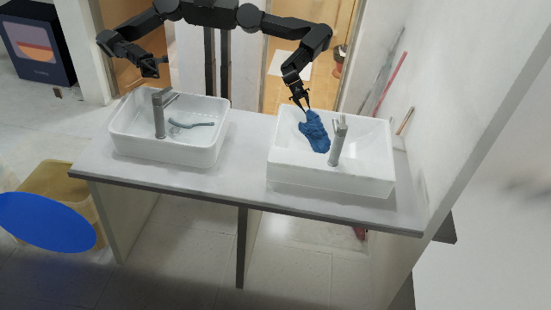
How far apart, point to point, are the sink tap at pixel (337, 140) and the blue disc at pixel (31, 214)? Answer: 1.6m.
For the log: distance between the red broom at pixel (375, 110) and pixel (135, 48)? Answer: 1.3m.
Is the white sink basin at pixel (137, 148) at less than 0.72m from the camera? True or false? Answer: False.
